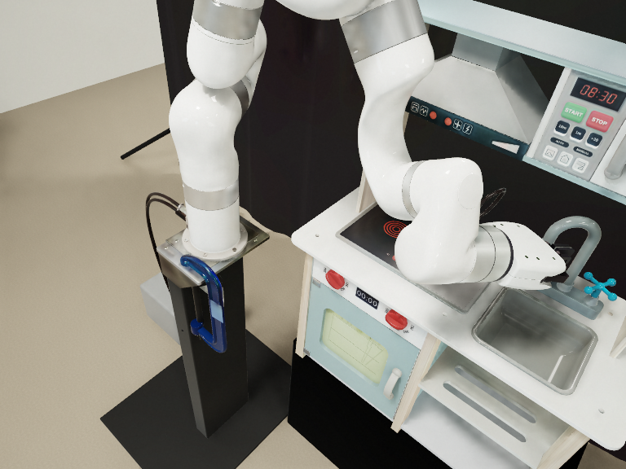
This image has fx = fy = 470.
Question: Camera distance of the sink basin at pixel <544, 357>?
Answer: 31.0 in

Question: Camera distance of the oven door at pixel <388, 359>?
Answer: 35.2 in

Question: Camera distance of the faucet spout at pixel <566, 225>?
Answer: 28.1 in

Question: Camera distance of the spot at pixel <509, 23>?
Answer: 26.1 in

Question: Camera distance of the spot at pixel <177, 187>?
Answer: 89.0 in

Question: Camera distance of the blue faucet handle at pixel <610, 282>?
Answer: 30.1 in

